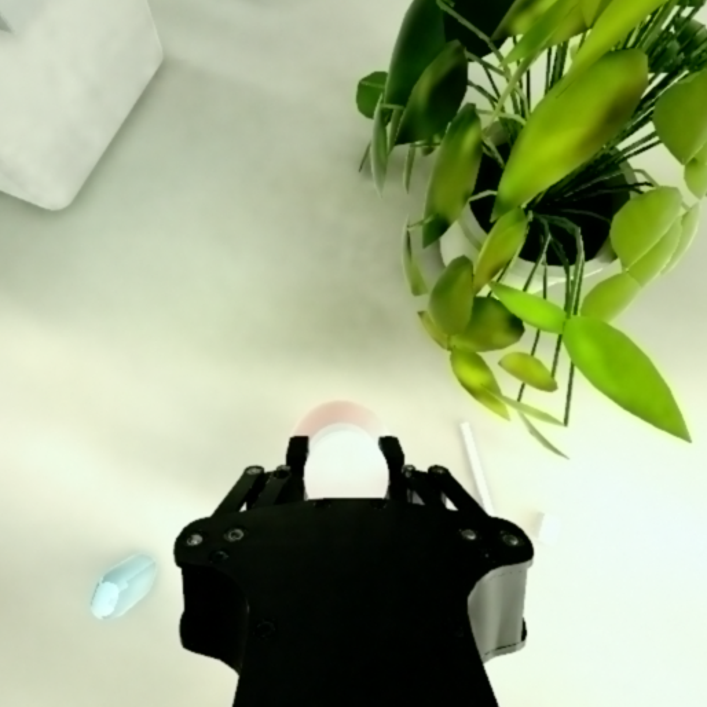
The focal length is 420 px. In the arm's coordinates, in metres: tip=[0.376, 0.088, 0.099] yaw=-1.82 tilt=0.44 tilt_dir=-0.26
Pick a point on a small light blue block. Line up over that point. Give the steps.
Small light blue block: at (112, 596)
Where the gripper would land: (341, 456)
Gap right in the picture ≈ -0.161 m
Gap up in the picture ≈ -0.101 m
Picture right, in the arm's axes = (cos(yaw), sin(yaw)) = (cos(-1.82), sin(-1.82)) = (-0.247, -0.969)
Picture up, in the arm's axes = (-sin(yaw), cos(yaw)) = (0.969, -0.247)
Move = gap right * picture right + gap up * picture up = -0.161 * (-0.247, -0.969) + (-0.101) * (0.969, -0.247) = (-0.058, 0.181) m
New position = tip + move = (0.376, 0.088) + (-0.058, 0.181) = (0.318, 0.269) m
Length of the move = sqrt((-0.058)^2 + 0.181^2) = 0.190 m
Lined up before the move (within 0.02 m)? 0.190 >= 0.02, so no
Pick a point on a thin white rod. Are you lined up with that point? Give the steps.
Thin white rod: at (468, 443)
Where the gripper would land: (341, 456)
Gap right in the picture ≈ 0.121 m
Gap up in the picture ≈ 0.006 m
Picture right, in the arm's axes = (cos(yaw), sin(yaw)) = (cos(-1.82), sin(-1.82)) = (-0.247, -0.969)
Picture up, in the arm's axes = (-sin(yaw), cos(yaw)) = (0.969, -0.247)
Move = gap right * picture right + gap up * picture up = 0.121 * (-0.247, -0.969) + 0.006 * (0.969, -0.247) = (-0.024, -0.119) m
New position = tip + move = (0.376, 0.088) + (-0.024, -0.119) = (0.352, -0.031) m
Length of the move = sqrt((-0.024)^2 + (-0.119)^2) = 0.121 m
Lined up (within 0.02 m)? 0.121 >= 0.02, so no
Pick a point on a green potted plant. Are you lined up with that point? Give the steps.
Green potted plant: at (523, 180)
Where the gripper would land: (341, 456)
Gap right in the picture ≈ 0.099 m
Gap up in the picture ≈ 0.144 m
Picture right, in the arm's axes = (cos(yaw), sin(yaw)) = (cos(-1.82), sin(-1.82)) = (-0.247, -0.969)
Picture up, in the arm's axes = (-sin(yaw), cos(yaw)) = (0.969, -0.247)
Move = gap right * picture right + gap up * picture up = 0.099 * (-0.247, -0.969) + 0.144 * (0.969, -0.247) = (0.115, -0.131) m
New position = tip + move = (0.376, 0.088) + (0.115, -0.131) = (0.491, -0.043) m
Length of the move = sqrt(0.115^2 + (-0.131)^2) = 0.174 m
Lined up (within 0.02 m)? 0.174 >= 0.02, so no
